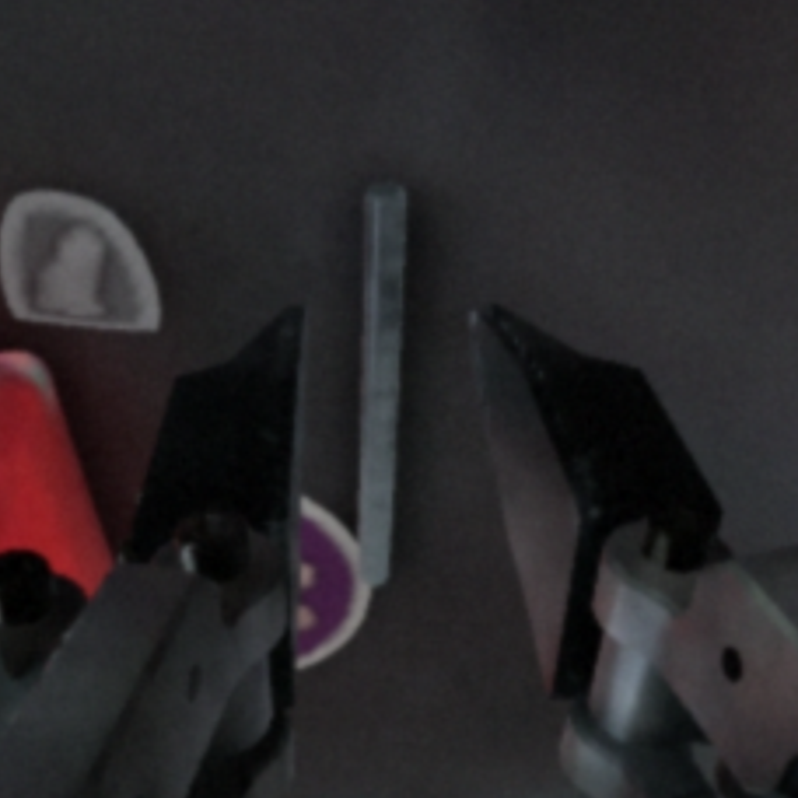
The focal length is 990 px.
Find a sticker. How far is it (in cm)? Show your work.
Position in the image: (75, 239)
Opposite edges: (0, 259), (147, 259)
Size in pixels = 147 - 0 = 147 px
Real size ≈ 2.6 cm
Depth = focal length * real size / size in pixels = 990 * 2.6 / 147 = 17.5 cm
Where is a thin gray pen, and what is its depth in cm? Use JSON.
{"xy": [386, 316], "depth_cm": 16.7}
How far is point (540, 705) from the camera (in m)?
0.240
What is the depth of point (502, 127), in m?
0.154
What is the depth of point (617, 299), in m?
0.171
